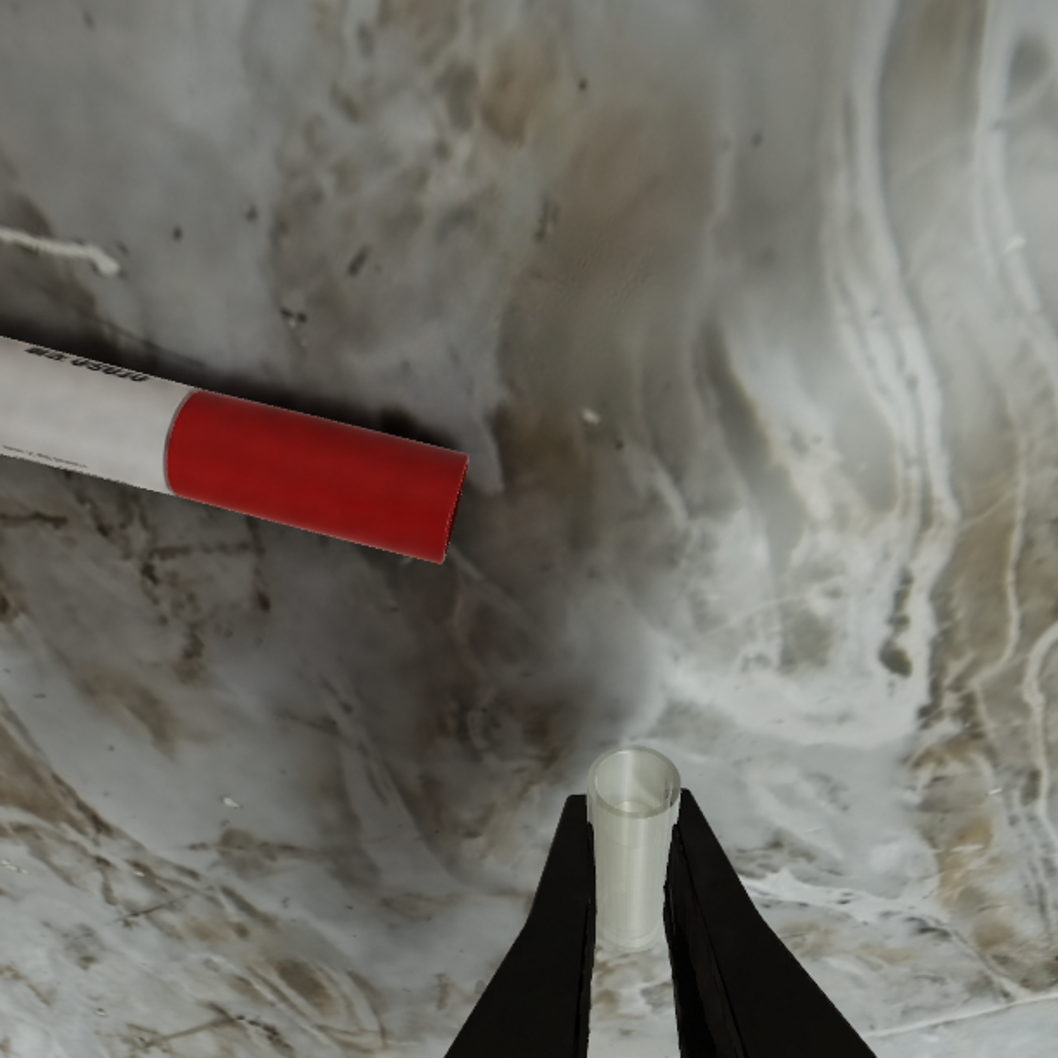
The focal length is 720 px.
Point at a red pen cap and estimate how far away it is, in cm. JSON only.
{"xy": [243, 445], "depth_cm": 9.5}
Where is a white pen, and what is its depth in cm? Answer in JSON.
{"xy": [125, 444], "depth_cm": 9.4}
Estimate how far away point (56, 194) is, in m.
0.093
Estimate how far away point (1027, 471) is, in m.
0.116
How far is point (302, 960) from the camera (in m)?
0.187
